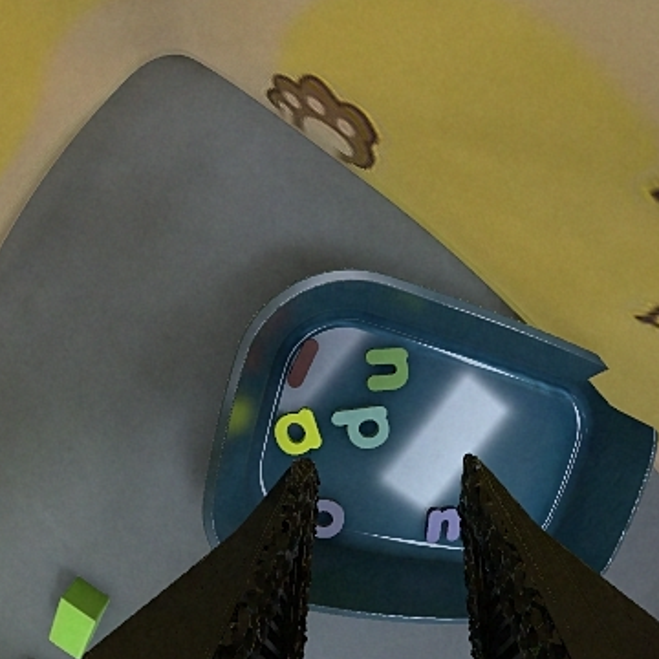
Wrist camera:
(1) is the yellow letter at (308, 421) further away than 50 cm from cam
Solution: Nope.
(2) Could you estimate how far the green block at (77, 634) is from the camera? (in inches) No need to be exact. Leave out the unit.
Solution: 7
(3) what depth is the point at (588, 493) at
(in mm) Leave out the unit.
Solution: 216
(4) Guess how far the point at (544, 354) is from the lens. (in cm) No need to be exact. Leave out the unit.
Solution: 19
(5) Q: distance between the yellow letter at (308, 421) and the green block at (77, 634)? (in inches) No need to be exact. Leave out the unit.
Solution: 10
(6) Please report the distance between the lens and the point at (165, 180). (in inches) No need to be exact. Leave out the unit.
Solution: 9
